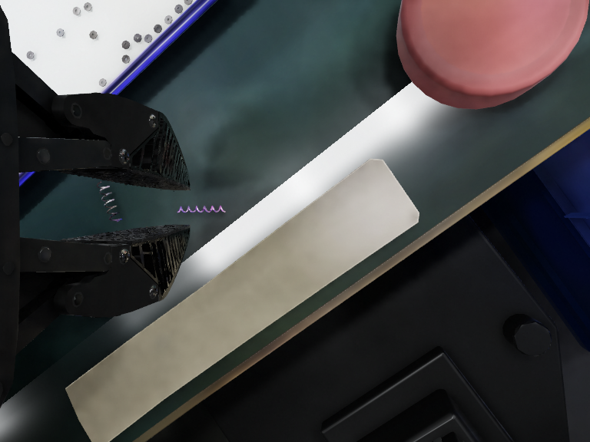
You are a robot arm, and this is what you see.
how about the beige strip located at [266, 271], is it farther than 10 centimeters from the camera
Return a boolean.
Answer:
true
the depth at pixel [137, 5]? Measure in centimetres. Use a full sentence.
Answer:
From the viewpoint of this photo, pixel [137, 5] is 22.7 centimeters away.
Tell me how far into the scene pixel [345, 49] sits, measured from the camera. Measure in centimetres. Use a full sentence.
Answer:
The image puts pixel [345, 49] at a depth of 21.0 centimeters.
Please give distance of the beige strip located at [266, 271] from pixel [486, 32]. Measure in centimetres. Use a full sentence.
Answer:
Measured in 3D, the distance from the beige strip located at [266, 271] to pixel [486, 32] is 15.6 centimeters.
